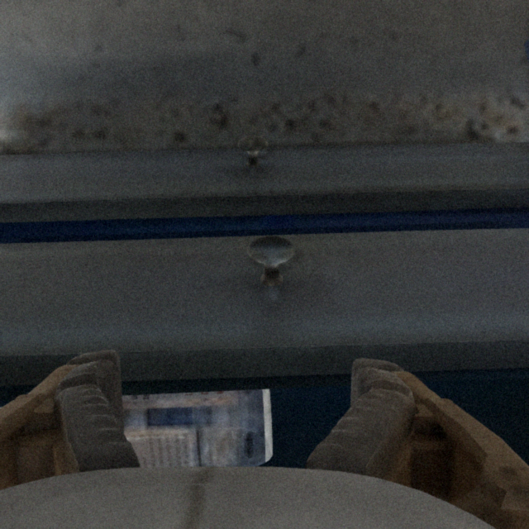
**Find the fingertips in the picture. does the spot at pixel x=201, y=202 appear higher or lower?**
higher

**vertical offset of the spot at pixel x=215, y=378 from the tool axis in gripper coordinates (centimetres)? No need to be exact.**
5 cm down

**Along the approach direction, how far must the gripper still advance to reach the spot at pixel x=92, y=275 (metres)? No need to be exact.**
about 0.22 m

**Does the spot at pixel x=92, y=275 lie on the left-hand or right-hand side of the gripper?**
left

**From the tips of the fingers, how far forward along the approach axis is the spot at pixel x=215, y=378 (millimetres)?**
about 138 mm

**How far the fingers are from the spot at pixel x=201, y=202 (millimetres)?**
about 362 mm

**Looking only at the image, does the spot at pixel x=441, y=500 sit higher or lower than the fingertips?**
lower

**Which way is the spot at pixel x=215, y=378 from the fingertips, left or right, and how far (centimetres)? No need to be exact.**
2 cm left

